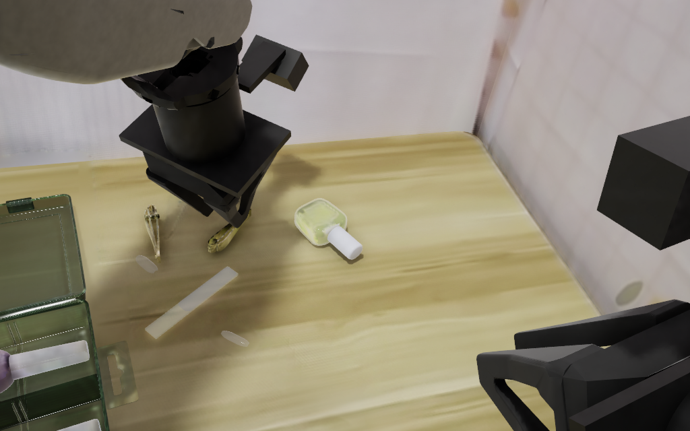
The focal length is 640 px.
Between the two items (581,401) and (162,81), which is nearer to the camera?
(581,401)

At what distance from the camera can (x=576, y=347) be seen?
216 millimetres

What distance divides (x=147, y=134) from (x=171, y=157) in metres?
0.03

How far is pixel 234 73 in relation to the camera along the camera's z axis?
0.39 meters

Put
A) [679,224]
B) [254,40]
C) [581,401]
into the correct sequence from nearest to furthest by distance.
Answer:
[679,224]
[581,401]
[254,40]

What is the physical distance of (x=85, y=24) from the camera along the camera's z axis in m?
0.24

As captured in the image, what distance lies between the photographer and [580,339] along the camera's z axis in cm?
25.0

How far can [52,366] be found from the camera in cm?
42.6

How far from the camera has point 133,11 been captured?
260 mm

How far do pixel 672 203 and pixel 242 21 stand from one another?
0.26 meters

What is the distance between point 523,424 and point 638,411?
0.262ft

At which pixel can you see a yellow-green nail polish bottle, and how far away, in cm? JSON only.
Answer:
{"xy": [325, 213], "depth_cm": 55.0}

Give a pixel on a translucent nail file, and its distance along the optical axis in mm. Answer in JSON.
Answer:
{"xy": [174, 313], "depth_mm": 481}

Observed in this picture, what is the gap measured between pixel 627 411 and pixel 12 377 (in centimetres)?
38.5

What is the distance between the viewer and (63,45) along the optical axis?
235mm

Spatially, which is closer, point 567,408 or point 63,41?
point 567,408

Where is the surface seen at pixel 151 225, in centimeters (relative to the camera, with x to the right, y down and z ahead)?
(-16.2, 0.9, 53.3)

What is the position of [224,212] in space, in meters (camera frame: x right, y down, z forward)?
(-0.086, -0.002, 0.454)

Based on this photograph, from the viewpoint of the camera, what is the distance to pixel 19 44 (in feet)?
0.72
